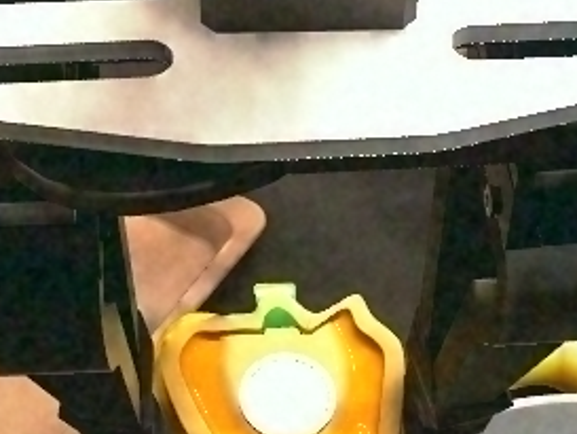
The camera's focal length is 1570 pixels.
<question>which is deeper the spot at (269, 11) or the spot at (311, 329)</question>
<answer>The spot at (311, 329)</answer>
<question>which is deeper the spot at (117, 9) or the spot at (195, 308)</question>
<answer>The spot at (195, 308)</answer>
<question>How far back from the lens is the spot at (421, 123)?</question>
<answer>About 7.8 inches</answer>
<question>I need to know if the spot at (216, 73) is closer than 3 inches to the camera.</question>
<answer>No</answer>
